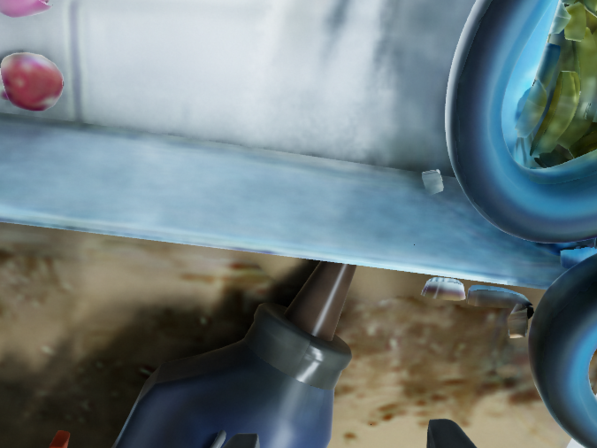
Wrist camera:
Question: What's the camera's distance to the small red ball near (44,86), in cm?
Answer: 14.7 centimeters

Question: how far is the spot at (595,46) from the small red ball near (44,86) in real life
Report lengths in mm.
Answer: 83 millimeters

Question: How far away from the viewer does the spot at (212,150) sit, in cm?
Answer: 15.4 centimeters

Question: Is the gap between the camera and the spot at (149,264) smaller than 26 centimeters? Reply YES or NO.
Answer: YES

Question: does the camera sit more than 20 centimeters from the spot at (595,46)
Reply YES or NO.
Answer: NO

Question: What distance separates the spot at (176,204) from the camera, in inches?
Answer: 5.3 inches

